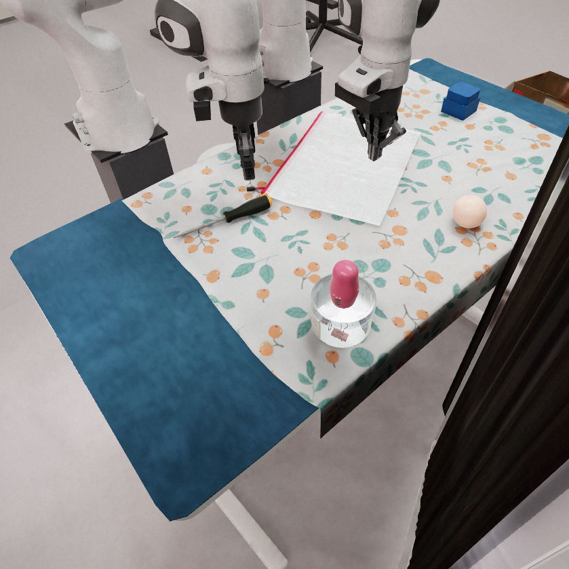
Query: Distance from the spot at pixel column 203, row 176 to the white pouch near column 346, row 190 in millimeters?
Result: 307
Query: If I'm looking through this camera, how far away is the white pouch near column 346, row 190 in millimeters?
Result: 956
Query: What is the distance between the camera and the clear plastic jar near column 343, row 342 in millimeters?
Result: 705
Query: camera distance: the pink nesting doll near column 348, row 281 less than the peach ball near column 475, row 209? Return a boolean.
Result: True
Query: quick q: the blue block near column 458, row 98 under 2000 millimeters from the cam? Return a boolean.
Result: True
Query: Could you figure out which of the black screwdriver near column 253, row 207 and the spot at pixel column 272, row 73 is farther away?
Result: spot at pixel column 272, row 73
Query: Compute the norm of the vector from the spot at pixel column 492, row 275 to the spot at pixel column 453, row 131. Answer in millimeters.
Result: 414
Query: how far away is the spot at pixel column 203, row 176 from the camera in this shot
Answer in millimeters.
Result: 1010
